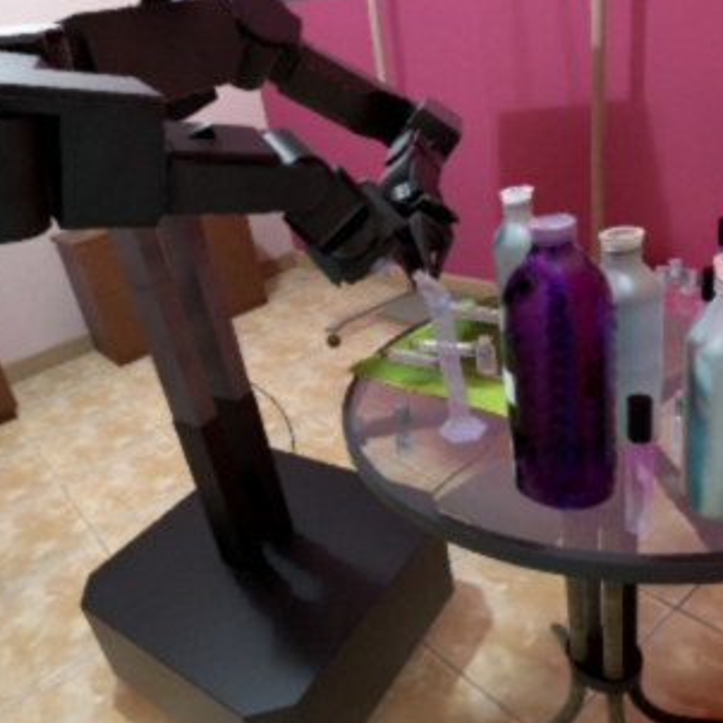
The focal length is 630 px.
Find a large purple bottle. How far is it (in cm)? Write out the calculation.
Location: (559, 439)
Edges: (557, 213), (557, 509)
Apparent size = 509 - 213 = 296 px
Physical size ≈ 25.9 cm
Distance = focal length × physical size / apparent size = 630 × 25.9 / 296 = 55.1 cm
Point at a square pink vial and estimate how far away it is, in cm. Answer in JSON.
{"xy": [642, 523], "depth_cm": 51.7}
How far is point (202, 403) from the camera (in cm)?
112.6
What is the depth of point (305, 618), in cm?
113.6
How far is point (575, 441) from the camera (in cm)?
53.4
